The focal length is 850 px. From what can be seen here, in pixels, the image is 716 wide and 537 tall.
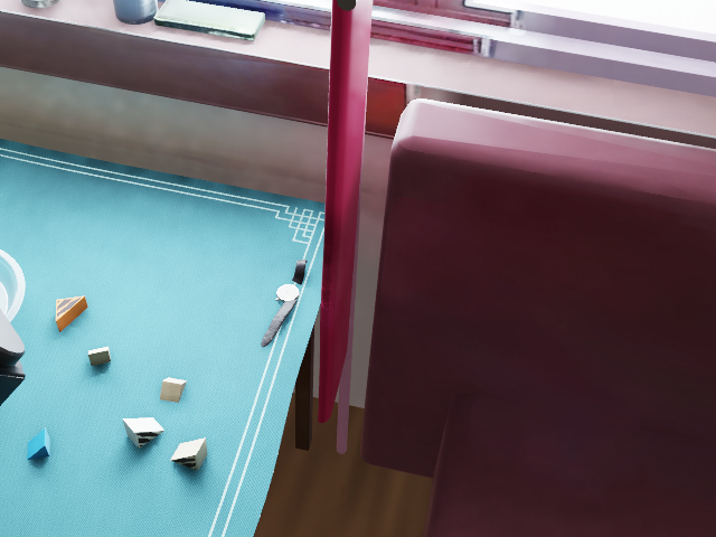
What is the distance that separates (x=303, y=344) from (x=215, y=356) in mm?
129

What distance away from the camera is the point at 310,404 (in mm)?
1796

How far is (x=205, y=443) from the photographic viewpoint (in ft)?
3.60

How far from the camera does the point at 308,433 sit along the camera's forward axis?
1.87 m

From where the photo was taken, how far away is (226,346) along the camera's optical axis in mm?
1241

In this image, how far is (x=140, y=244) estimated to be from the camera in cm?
137.0

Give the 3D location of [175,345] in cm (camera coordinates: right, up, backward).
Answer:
(-26.7, -11.2, -123.9)

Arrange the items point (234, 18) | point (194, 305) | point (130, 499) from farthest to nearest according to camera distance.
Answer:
point (234, 18)
point (194, 305)
point (130, 499)

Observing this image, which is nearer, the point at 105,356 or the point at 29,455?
the point at 29,455

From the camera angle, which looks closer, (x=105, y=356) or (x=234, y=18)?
(x=105, y=356)

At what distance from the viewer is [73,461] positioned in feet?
3.62

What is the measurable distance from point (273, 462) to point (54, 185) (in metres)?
0.66

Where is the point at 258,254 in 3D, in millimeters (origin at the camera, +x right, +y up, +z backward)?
(-159, 23, -1366)

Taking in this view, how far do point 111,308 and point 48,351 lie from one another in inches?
4.39

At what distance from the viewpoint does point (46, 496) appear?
1.07 meters

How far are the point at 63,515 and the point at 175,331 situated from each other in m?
0.31

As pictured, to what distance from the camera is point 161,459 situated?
1.11m
